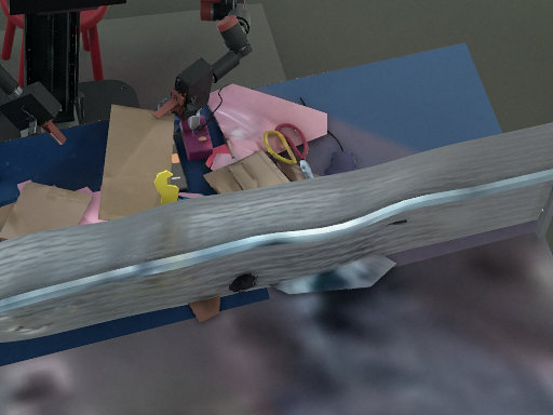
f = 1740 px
- Range to the pink paper sheet at (245, 125)?
- 4.45 meters
- How far do you reckon the pink paper sheet at (245, 125) is from the point at (423, 90)?
- 0.51 meters
- I need to know if the point at (395, 14) is closer than 14 meters to the camera.
- Yes
- Please compare the point at (324, 162) and the point at (143, 229) and say which is nearer to the camera.
- The point at (143, 229)
- The point at (95, 161): more than 1.8 meters from the lens or not?
- Yes
- How far apart are the point at (95, 161) and the point at (143, 229) in real space, point to point?
- 0.63 meters
- please estimate depth for the point at (413, 386)
- 4.05 meters
- The point at (423, 90) is less than 2 meters from camera, true?
- No
